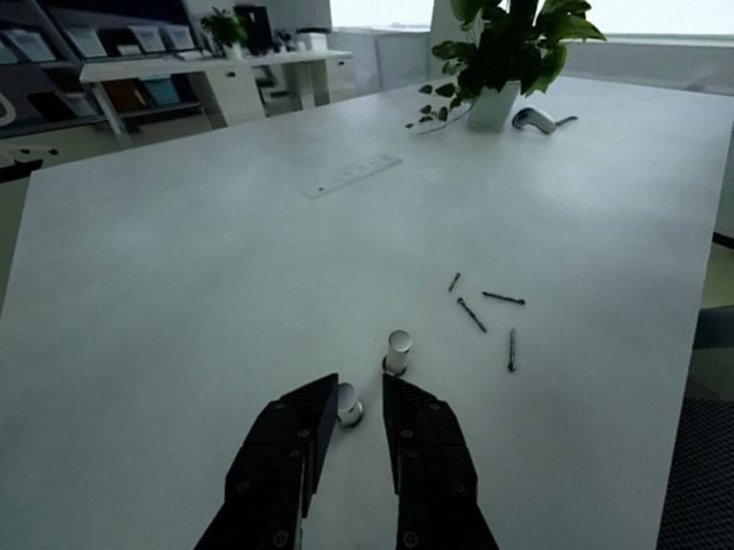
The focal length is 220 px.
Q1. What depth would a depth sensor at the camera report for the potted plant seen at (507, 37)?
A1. roughly 57 cm

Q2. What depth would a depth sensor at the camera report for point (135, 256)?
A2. roughly 36 cm

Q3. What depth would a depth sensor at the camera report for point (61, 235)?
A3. roughly 40 cm

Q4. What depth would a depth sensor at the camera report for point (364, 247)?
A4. roughly 37 cm

